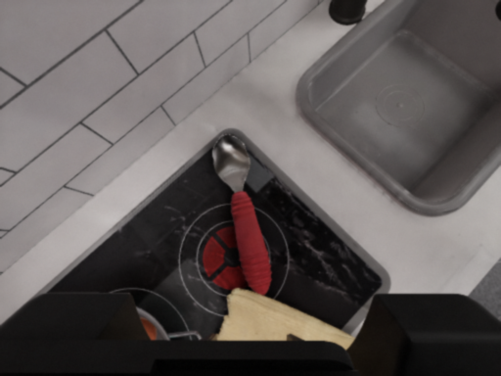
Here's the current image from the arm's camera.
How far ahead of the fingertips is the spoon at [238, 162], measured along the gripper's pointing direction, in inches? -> around 4.3 in
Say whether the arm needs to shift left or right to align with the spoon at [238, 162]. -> left
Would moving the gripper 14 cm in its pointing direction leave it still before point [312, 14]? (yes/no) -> yes
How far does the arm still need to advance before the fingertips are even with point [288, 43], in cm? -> around 18.1 cm
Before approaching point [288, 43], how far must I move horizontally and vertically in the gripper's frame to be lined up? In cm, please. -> right 3.7 cm; up 18.9 cm
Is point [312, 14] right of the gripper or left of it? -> right
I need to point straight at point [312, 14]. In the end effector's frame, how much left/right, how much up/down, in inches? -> right 2.5 in; up 8.6 in
